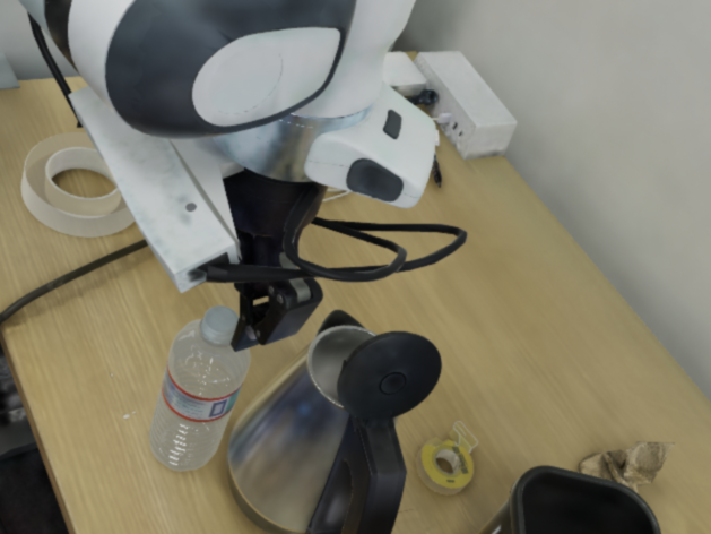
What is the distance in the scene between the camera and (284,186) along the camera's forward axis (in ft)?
1.421

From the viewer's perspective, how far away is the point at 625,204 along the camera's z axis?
112.8cm

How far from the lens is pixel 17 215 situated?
0.822 metres

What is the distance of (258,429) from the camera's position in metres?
0.639

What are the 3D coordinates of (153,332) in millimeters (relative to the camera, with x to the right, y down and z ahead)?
(-202, 65, 782)

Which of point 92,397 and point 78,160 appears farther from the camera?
point 78,160

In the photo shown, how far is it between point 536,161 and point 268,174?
90.7 centimetres

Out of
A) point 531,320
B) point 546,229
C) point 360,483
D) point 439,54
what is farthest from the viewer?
point 439,54

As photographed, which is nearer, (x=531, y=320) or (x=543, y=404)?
(x=543, y=404)

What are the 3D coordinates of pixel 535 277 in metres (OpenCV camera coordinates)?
(0.234, 0.014, 1.017)

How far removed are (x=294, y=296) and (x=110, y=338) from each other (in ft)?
1.176

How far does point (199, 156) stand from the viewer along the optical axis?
1.339 ft

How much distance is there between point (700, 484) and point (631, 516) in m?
0.292

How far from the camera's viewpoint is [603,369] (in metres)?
0.947

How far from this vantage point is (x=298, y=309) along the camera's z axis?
477 mm

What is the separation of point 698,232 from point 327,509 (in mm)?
679

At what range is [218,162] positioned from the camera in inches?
16.20
